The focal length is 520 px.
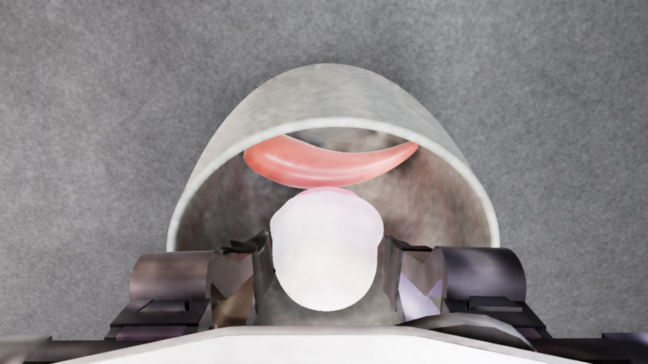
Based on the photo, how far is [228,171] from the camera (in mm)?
222

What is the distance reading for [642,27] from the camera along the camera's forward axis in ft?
0.74

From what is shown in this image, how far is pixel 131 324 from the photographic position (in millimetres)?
113

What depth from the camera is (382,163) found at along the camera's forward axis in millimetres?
222

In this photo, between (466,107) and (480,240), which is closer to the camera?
(480,240)

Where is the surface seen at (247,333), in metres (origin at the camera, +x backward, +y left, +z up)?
(-0.083, 0.012, -0.024)

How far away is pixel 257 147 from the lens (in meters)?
0.22

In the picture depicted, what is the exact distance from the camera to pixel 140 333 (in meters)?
0.11

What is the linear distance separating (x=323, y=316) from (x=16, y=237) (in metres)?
0.18

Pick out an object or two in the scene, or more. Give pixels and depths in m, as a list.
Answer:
- red chile [295,170]: 0.218 m

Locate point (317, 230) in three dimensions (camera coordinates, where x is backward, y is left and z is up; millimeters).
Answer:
(-193, 2, -18)

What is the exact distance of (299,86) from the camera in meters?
0.17

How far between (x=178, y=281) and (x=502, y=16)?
17.7 centimetres

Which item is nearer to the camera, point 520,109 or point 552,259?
point 520,109

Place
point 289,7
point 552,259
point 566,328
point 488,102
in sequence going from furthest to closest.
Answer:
point 566,328, point 552,259, point 488,102, point 289,7

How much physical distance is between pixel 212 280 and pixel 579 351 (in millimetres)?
84

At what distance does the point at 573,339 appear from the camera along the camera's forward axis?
0.351 feet

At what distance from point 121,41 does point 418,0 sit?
12.9cm
